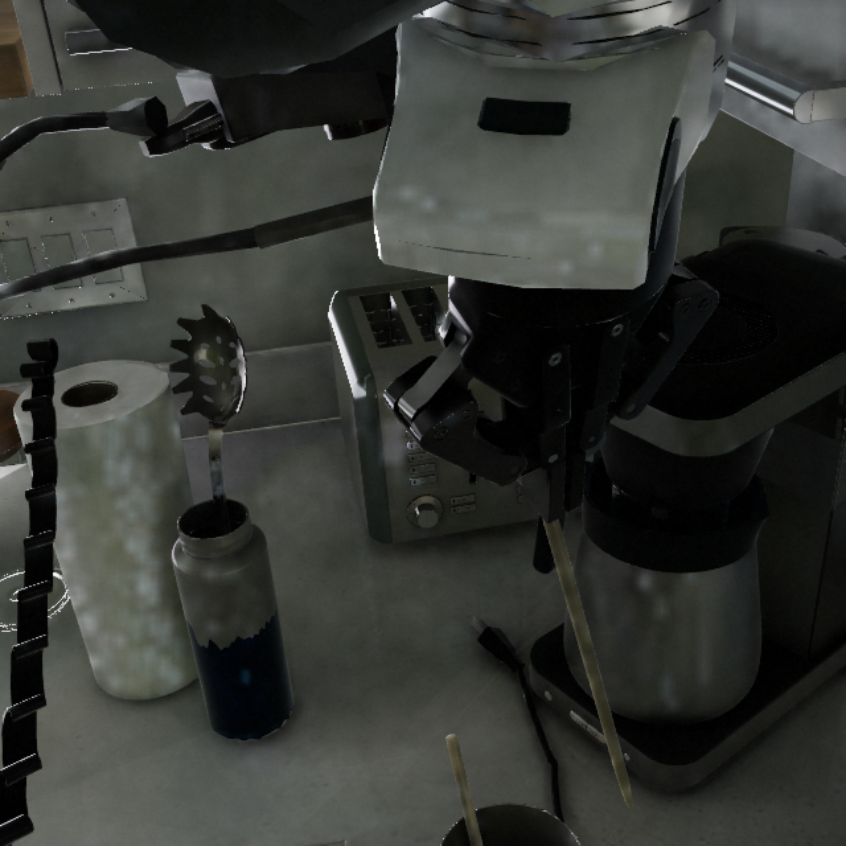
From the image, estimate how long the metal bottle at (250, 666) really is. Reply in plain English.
I'd say 20.6 cm.
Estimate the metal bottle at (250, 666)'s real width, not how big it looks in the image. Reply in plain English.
7.2 cm wide.
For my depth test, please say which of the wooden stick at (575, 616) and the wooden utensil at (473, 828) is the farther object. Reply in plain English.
Probably the wooden utensil.
